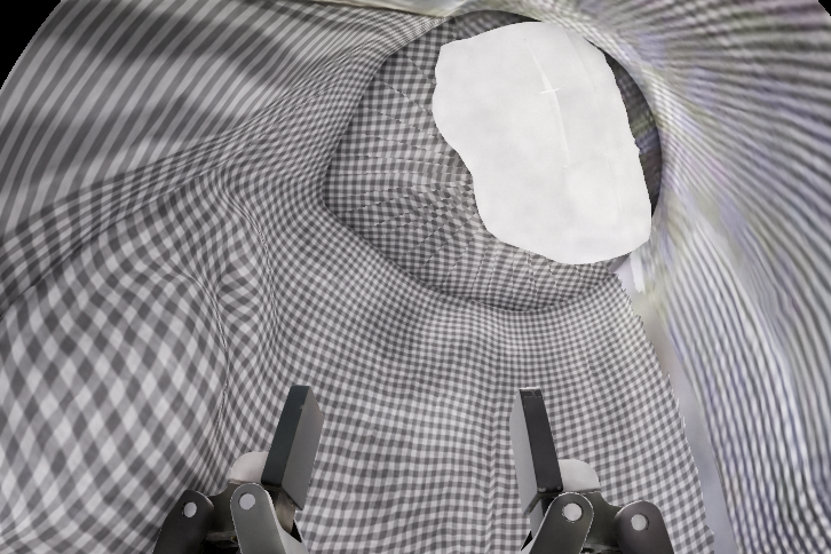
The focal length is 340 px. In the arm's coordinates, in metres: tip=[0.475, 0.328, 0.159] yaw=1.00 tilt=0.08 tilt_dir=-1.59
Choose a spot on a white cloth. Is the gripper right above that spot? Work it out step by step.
White cloth: pixel (498, 104)
Going straight down, the gripper lands at: (444, 190)
Gap right in the picture ~ 0.037 m
Gap up in the picture ~ 0.075 m
Picture right, in the arm's axes = (cos(yaw), sin(yaw)) = (cos(1.00), sin(1.00)) = (0.540, 0.841)
Picture up, in the arm's axes = (-sin(yaw), cos(yaw)) = (-0.841, 0.540)
Move = gap right * picture right + gap up * picture up = 0.037 * (0.540, 0.841) + 0.075 * (-0.841, 0.540) = (-0.043, 0.072) m
Goal = tip + move = (0.475, 0.328) + (-0.043, 0.072) = (0.432, 0.400) m
Distance to move = sqrt((-0.043)**2 + 0.072**2) = 0.084 m
Lined up (within 0.02 m)? 0.084 >= 0.02, so no
